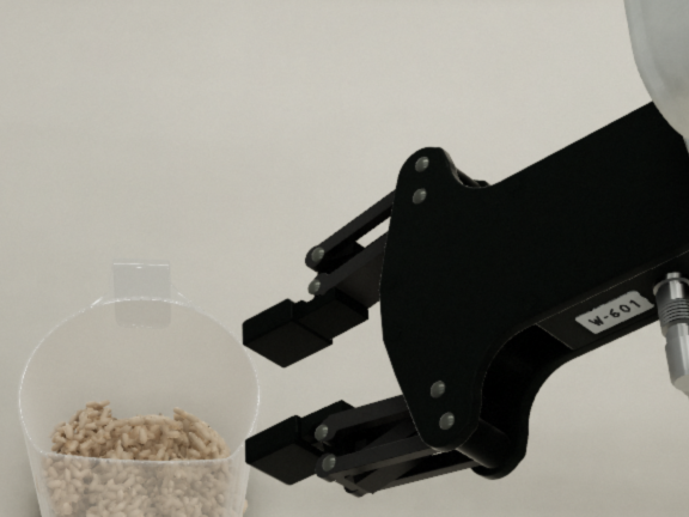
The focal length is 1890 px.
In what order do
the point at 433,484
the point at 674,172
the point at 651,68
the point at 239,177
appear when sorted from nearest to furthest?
the point at 651,68, the point at 674,172, the point at 433,484, the point at 239,177

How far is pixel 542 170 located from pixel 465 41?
283 millimetres

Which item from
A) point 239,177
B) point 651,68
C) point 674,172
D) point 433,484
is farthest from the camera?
point 239,177

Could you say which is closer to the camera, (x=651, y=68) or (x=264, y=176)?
(x=651, y=68)

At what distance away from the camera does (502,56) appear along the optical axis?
74.8 cm

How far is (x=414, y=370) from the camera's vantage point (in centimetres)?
47.5

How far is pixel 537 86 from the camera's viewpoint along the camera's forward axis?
739 mm

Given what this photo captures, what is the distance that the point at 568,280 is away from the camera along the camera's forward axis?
1.489 feet

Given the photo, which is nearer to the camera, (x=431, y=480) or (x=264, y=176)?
(x=431, y=480)

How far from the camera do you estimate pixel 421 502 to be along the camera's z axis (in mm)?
621

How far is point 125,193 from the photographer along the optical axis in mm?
692

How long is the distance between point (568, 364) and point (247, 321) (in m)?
0.17

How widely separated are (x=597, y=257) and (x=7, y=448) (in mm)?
250

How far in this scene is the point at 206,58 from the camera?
28.97 inches

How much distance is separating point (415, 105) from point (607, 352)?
129 mm

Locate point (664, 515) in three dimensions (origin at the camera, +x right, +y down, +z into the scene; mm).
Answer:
(105, 84, 625)

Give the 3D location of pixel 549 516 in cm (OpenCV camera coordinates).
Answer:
(6.7, 8.4, 62.1)

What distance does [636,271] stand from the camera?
444 millimetres

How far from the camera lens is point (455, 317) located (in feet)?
1.55

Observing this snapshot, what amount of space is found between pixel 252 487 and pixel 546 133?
0.635 ft

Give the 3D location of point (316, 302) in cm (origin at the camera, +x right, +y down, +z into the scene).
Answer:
(-0.8, 1.2, 51.8)

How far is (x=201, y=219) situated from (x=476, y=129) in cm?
11.4

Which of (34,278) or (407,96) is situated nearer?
(34,278)
